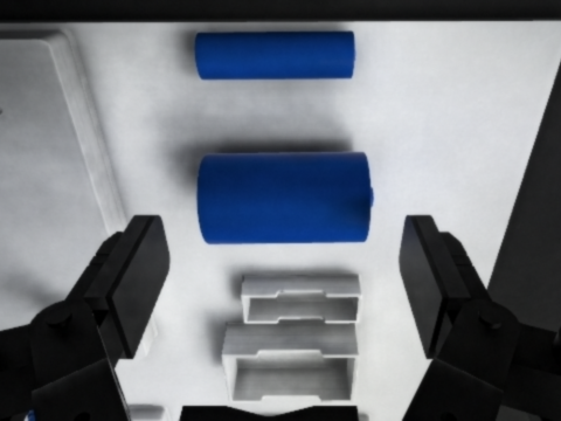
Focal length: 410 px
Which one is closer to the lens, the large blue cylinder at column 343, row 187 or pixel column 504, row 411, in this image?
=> The large blue cylinder at column 343, row 187
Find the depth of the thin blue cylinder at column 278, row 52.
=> 12.8 cm
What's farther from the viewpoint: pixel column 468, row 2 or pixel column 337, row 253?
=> Pixel column 337, row 253
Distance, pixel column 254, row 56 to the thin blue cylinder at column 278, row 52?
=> 0.8 cm
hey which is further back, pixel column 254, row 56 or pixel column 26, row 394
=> Pixel column 254, row 56
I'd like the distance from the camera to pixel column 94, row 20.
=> 14.3 cm
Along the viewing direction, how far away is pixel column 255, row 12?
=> 14.1 cm
